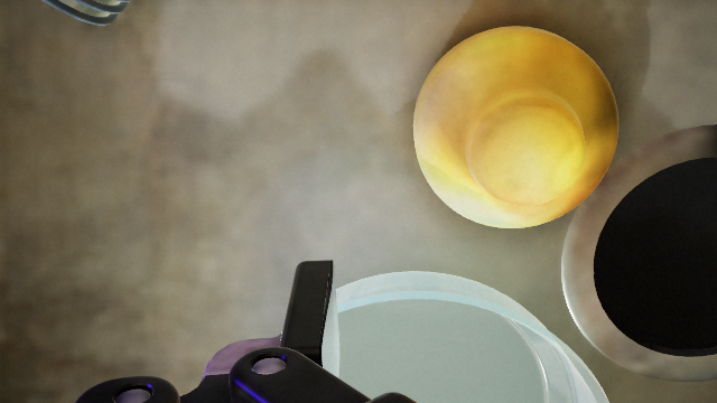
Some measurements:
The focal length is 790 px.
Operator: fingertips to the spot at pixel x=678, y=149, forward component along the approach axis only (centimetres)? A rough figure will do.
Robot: 12cm
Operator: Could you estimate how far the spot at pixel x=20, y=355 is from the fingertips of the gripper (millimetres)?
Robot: 236mm
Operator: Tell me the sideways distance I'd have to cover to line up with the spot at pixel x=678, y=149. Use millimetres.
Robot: right 72mm
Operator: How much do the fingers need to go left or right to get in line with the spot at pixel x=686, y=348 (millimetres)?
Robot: right 89mm
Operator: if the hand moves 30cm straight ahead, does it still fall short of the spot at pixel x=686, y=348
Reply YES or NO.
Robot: NO
